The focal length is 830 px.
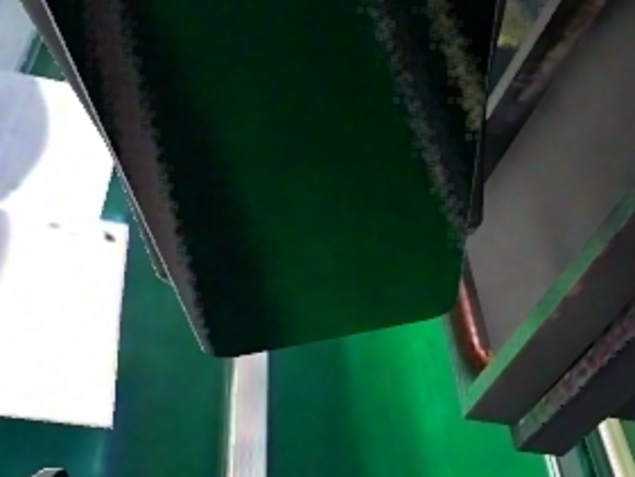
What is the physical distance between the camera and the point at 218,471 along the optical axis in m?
0.56

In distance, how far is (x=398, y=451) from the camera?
2.027 ft

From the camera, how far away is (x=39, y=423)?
55.2 cm

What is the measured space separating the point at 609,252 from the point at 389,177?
96 mm

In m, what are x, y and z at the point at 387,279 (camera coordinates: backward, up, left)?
(-0.221, -0.011, -0.019)

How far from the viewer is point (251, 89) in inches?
6.04

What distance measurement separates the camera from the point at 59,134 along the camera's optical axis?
53.1 cm

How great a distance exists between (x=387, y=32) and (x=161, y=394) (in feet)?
1.59

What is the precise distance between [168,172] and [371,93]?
0.04m

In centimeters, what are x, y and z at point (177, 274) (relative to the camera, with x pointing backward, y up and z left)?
(-20.2, -0.9, 3.3)

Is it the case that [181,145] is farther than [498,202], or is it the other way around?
[498,202]

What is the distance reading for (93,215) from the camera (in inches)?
19.29

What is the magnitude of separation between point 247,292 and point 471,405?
0.424ft

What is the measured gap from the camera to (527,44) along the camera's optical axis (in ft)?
1.04

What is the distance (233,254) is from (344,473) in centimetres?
42.6

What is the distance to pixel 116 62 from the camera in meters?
0.14

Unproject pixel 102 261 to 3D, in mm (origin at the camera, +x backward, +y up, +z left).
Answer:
(-470, -12, 118)

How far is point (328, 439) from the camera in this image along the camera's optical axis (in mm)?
607

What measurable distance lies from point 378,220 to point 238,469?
0.33m
